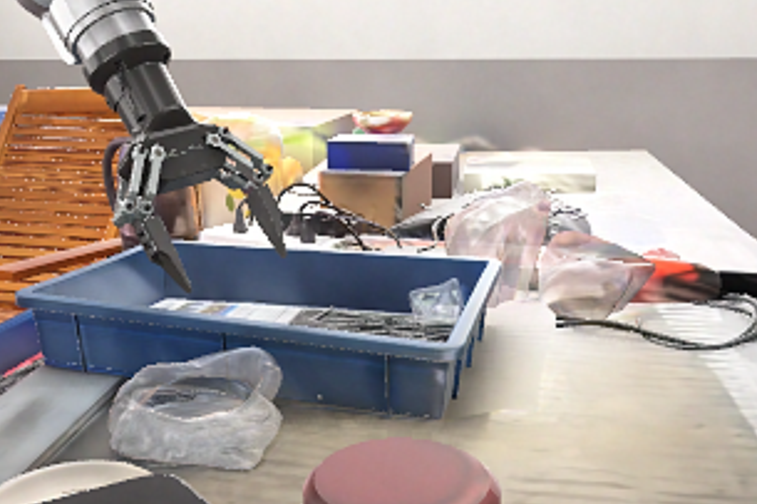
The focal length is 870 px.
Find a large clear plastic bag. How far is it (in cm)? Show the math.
Position in the image: (189, 425)
Edges: (112, 408), (275, 408)
Size in pixels = 275 - 112 = 163 px
True size ≈ 13.5 cm
Distance from the camera = focal length · true size / size in pixels = 870 · 13.5 / 163 = 72.1 cm
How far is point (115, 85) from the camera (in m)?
0.65
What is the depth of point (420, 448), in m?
0.30
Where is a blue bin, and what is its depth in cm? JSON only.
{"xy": [413, 376], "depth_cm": 73.7}
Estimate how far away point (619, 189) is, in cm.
172.8
